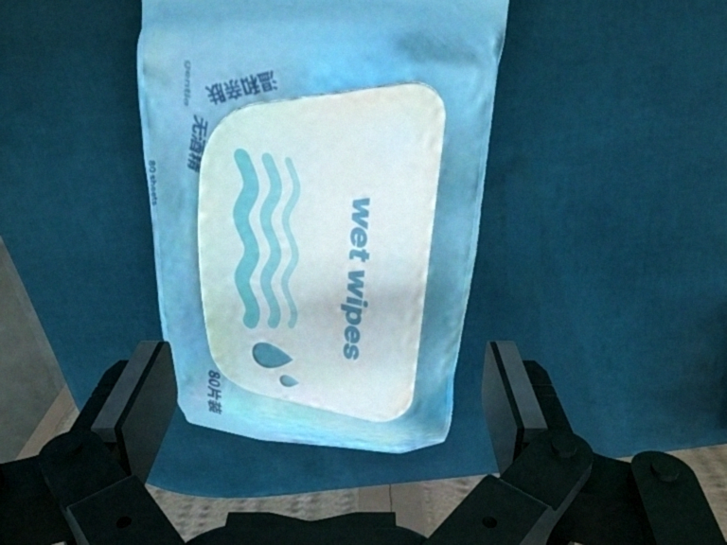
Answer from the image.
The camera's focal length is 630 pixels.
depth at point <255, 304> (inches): 8.6
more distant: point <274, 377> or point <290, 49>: point <274, 377>
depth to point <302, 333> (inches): 8.8
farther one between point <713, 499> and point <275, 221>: point <713, 499>
